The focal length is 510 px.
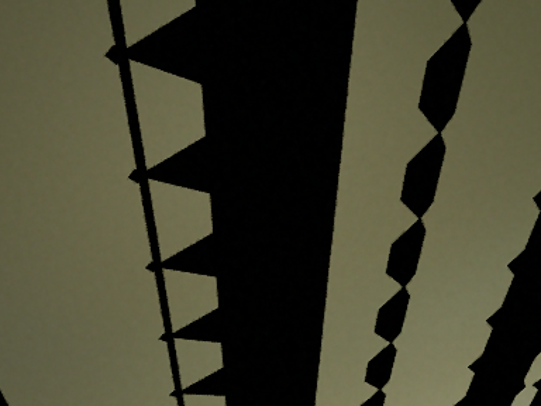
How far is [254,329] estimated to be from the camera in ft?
0.790

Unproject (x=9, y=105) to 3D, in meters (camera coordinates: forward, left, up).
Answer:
(0.151, 0.077, 0.029)

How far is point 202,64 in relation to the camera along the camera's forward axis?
0.160 m

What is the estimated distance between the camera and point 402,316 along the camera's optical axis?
26.8 cm

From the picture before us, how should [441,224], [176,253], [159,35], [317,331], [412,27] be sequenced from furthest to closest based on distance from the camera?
[317,331], [441,224], [176,253], [412,27], [159,35]

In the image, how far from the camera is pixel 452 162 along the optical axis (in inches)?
8.43

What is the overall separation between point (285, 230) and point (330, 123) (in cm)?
4.9

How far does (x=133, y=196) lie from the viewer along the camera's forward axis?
7.11 inches

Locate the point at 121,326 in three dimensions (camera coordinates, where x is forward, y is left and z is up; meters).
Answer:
(0.216, 0.063, -0.052)

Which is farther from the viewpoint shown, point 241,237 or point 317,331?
point 317,331

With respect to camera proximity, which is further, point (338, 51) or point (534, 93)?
point (534, 93)

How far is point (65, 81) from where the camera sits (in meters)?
0.151

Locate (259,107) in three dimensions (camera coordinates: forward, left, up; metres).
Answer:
(0.174, 0.004, 0.032)

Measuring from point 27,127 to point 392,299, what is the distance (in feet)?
0.602

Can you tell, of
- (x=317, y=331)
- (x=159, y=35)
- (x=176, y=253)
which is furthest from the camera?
(x=317, y=331)

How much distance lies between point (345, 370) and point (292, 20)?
7.71 inches

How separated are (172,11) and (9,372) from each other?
16.4 cm

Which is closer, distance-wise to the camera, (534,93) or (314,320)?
(534,93)

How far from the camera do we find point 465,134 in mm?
207

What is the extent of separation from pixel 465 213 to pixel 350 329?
81 millimetres

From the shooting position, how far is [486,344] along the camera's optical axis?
12.14 inches

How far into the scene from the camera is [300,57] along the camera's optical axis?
16.8 cm
